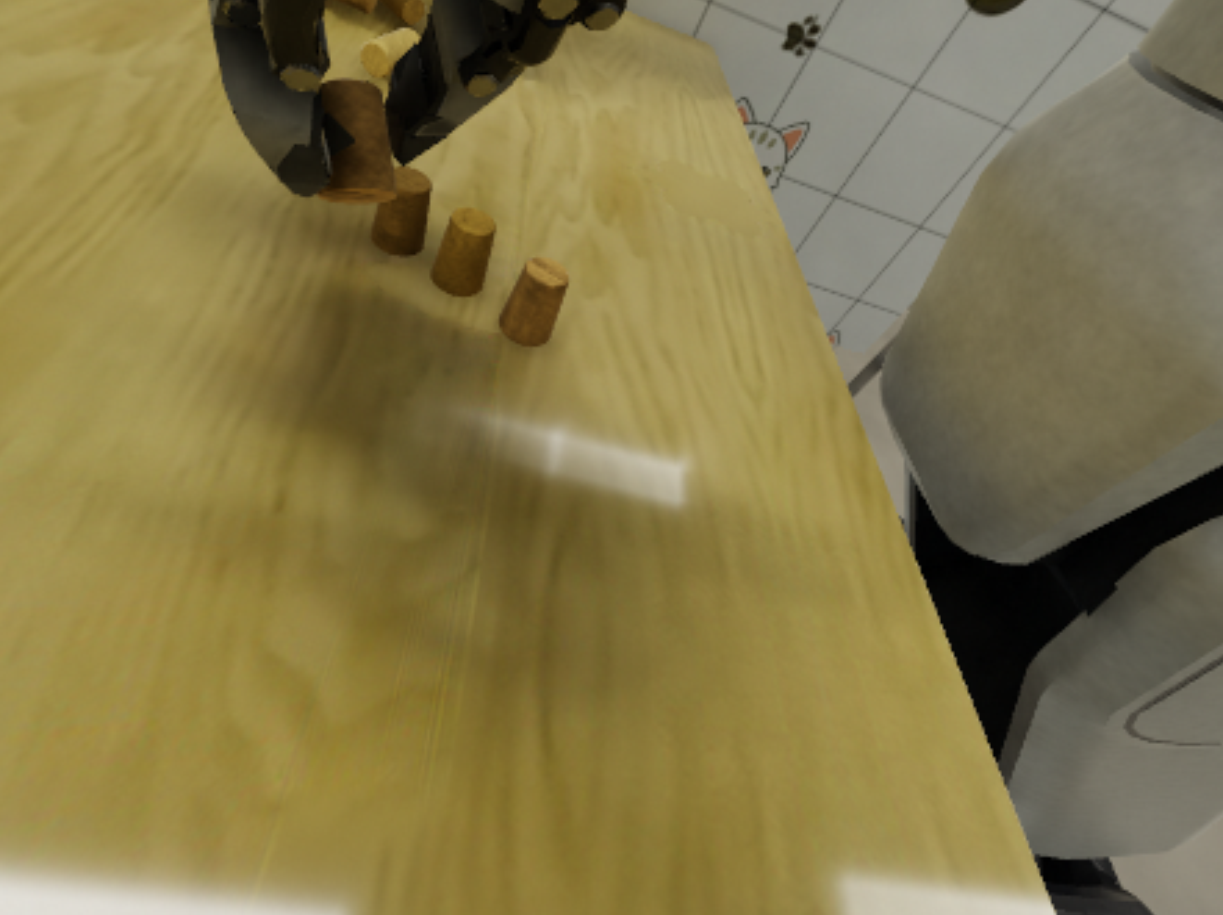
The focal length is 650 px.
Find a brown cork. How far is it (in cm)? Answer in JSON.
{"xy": [464, 259], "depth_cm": 25.2}
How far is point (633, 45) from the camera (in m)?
0.570
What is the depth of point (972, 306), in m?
0.297
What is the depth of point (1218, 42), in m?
0.219
